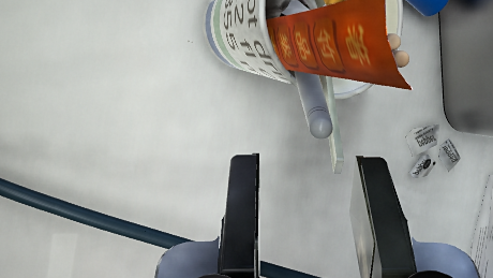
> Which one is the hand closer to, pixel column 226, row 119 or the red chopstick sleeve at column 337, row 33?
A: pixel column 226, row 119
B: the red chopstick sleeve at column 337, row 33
B: the red chopstick sleeve at column 337, row 33
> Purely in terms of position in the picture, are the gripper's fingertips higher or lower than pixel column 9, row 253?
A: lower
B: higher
B: higher
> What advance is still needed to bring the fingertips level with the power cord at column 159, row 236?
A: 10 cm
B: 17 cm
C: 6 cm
A: 10 cm
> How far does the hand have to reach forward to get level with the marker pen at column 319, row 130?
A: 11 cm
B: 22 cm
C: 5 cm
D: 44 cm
C: 5 cm
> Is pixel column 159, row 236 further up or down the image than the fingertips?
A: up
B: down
B: down
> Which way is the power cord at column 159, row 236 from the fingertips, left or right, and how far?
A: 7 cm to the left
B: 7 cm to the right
A: 7 cm to the left
